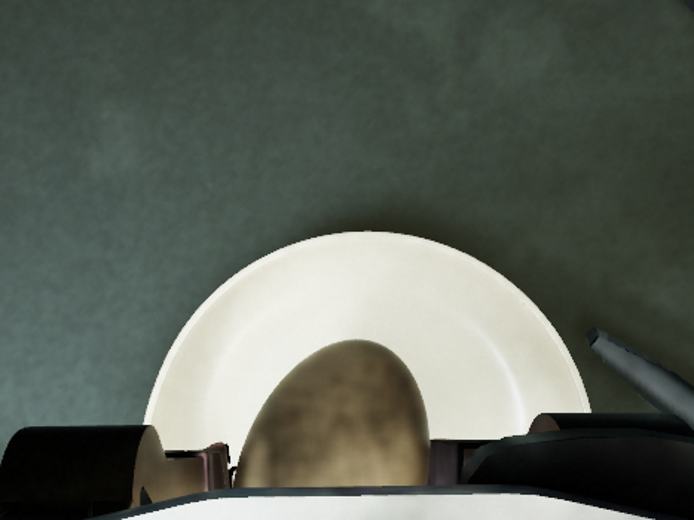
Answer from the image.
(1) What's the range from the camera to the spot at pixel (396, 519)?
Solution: 7.6 centimeters
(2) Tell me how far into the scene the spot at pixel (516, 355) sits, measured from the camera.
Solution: 24.4 centimeters
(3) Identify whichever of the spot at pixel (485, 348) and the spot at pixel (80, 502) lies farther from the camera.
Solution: the spot at pixel (485, 348)
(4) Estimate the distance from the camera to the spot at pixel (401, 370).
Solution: 18.3 centimeters
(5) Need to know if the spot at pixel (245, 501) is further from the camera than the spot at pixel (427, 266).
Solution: no
